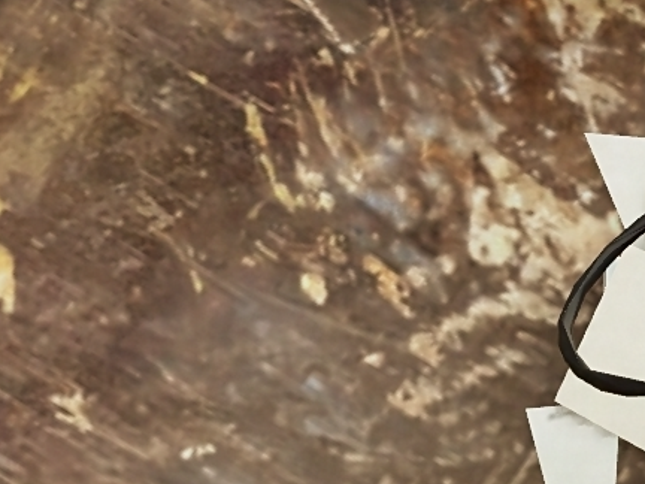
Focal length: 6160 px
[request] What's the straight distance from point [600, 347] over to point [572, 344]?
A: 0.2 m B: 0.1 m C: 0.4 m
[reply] A
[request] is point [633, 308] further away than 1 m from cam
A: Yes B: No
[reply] A
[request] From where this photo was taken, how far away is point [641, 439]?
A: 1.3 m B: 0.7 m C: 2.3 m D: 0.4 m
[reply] C
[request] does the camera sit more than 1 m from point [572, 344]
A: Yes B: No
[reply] A
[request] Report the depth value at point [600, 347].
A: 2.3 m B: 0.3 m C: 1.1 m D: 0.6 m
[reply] A
